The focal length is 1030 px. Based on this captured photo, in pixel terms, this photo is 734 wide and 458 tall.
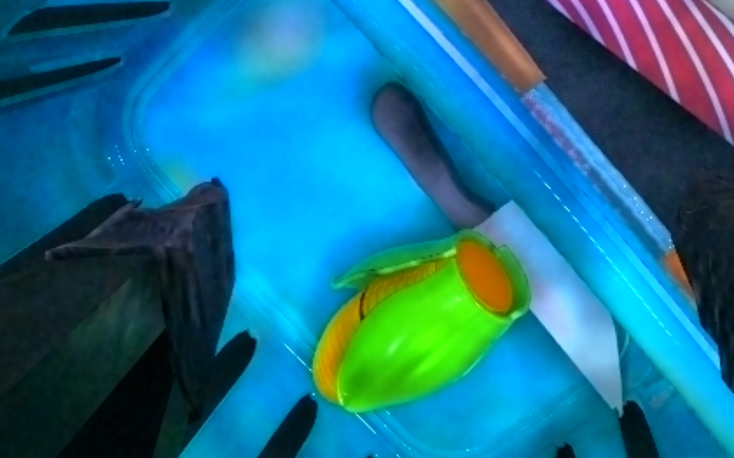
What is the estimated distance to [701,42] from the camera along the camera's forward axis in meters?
0.265

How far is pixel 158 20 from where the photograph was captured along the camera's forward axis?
1.047ft

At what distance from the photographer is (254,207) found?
346 millimetres

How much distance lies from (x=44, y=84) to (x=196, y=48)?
0.058 meters

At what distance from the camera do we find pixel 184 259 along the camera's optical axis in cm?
12.1

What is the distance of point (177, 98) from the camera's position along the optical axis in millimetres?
338

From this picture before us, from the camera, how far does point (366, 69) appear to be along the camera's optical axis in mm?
320

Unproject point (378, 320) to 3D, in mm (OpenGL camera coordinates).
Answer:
(3, -27, -304)

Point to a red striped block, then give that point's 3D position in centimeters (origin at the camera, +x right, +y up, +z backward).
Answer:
(722,58), at (9.4, 4.5, -26.5)

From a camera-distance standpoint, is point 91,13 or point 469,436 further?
point 469,436

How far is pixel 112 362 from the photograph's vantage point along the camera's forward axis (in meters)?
0.105

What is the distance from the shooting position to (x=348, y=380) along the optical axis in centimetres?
31.2

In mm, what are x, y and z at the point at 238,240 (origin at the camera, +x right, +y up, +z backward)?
(-43, -4, -352)

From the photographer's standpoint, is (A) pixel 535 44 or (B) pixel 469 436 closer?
(A) pixel 535 44

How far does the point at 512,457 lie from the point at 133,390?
25.2 cm

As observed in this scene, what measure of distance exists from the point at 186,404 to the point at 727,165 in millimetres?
226

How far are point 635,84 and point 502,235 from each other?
0.203ft

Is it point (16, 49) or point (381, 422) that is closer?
point (16, 49)
